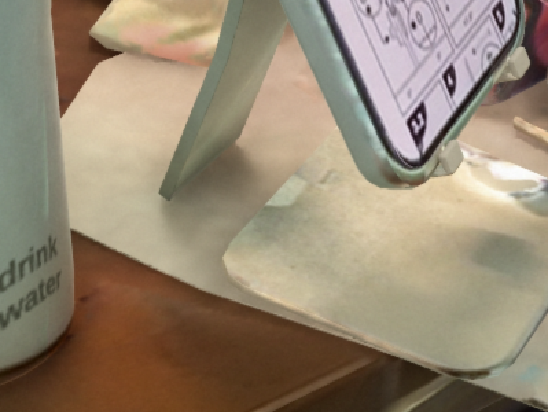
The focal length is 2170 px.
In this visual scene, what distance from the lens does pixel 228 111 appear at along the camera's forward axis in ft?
1.837

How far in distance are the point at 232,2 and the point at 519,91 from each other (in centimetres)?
12.0

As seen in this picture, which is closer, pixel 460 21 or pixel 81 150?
pixel 460 21

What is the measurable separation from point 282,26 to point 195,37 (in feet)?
0.225

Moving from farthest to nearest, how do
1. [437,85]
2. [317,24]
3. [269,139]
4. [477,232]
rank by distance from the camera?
[269,139] > [477,232] > [437,85] > [317,24]

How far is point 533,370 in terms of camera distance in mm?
512

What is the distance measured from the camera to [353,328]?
1.713 ft

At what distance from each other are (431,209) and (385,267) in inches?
1.06

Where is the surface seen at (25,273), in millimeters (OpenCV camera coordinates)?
(-57, 16, 500)

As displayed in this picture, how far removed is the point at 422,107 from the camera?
50.0 centimetres

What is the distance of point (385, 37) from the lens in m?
0.491

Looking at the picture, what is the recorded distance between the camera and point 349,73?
479mm

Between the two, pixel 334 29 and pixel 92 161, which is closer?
pixel 334 29

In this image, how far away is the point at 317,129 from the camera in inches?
23.37

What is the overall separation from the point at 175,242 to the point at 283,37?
0.101m

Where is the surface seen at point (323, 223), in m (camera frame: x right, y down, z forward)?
(0.013, 0.004, 0.555)

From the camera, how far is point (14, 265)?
49.6cm
